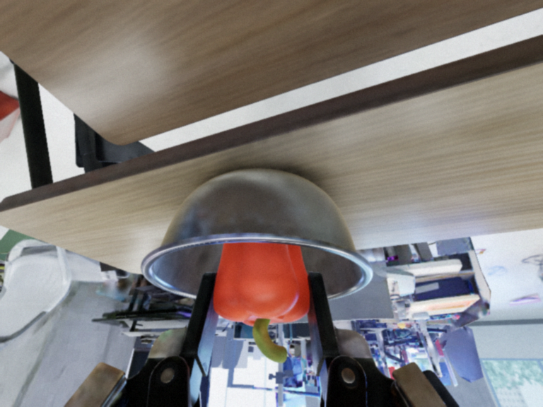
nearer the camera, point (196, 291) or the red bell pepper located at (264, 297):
red bell pepper located at (264, 297)
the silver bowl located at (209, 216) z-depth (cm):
9.3
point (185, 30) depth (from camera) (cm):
18.1
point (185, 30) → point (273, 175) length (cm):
15.9
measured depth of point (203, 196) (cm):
10.4
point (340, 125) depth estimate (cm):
9.8
